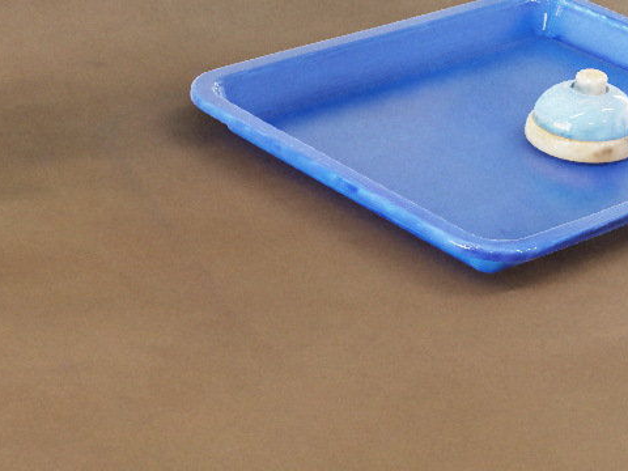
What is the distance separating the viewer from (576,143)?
1.056 m

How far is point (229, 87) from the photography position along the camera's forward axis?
1.074 m

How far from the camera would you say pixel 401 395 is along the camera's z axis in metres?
0.829

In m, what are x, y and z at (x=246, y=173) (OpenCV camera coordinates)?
(-0.038, -0.035, 1.020)

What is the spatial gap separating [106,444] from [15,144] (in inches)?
11.82

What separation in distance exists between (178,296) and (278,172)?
0.156m

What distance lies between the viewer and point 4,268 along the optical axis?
901 millimetres

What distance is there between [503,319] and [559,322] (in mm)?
28

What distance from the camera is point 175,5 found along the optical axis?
4.073 feet

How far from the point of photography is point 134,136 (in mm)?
1050

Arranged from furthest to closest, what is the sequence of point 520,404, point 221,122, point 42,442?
point 221,122
point 520,404
point 42,442

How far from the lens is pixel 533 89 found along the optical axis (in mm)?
1156

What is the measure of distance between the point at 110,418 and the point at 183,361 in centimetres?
5.8

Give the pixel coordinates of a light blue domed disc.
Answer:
[556, 128]

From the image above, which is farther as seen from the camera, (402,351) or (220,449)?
(402,351)

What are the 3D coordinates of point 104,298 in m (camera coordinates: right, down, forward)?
(-0.103, 0.031, 0.884)

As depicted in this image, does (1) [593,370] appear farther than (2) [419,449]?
Yes

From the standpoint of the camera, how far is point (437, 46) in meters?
1.184
